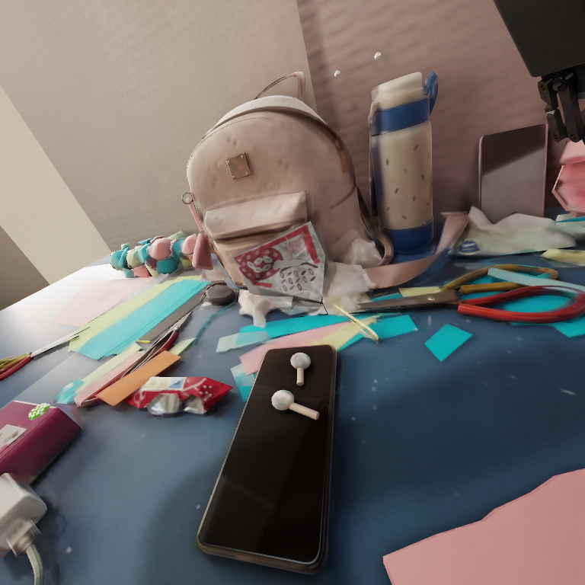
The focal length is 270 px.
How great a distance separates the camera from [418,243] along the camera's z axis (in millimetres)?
400

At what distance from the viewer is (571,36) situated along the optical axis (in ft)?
0.483

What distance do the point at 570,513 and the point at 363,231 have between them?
33.6 cm

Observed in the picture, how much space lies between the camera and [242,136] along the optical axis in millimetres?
330

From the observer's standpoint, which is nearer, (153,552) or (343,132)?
(153,552)

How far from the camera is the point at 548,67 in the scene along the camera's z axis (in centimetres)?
17.3

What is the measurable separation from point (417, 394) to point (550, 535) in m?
0.094

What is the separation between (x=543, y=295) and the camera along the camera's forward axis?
25.8cm

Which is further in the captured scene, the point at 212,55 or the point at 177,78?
the point at 177,78

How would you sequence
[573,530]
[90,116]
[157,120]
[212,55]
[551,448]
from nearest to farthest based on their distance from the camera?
1. [573,530]
2. [551,448]
3. [212,55]
4. [157,120]
5. [90,116]

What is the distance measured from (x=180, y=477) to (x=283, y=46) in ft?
1.787

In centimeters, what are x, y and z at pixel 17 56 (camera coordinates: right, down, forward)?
(-60.3, -51.6, 58.7)

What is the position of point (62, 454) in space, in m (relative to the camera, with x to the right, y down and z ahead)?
(-0.224, 0.157, 0.260)

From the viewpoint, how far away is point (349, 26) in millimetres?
373

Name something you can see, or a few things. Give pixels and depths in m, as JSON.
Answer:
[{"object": "smartphone", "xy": [288, 464], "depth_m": 0.182}, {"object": "pale pink backpack", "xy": [263, 153], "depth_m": 0.330}]

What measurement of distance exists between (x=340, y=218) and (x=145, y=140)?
0.493 m

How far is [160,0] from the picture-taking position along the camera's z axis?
16.81 inches

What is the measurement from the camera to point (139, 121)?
22.06 inches
